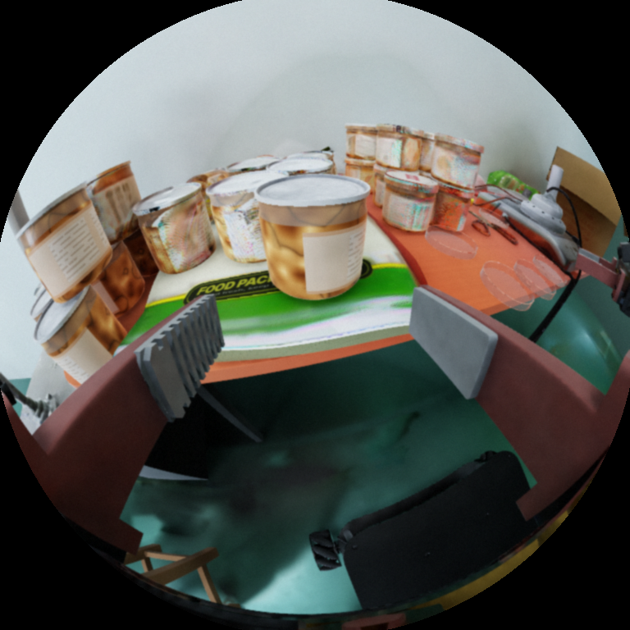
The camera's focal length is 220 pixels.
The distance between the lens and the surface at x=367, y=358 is 1000 millimetres.
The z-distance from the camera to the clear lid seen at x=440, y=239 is 300 millimetres.
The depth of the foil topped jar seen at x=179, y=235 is 185 millimetres.
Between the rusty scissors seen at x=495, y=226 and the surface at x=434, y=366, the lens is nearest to the rusty scissors seen at x=495, y=226.
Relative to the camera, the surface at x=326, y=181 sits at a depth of 157 millimetres.
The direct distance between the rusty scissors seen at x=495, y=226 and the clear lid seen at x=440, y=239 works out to 224 millimetres.
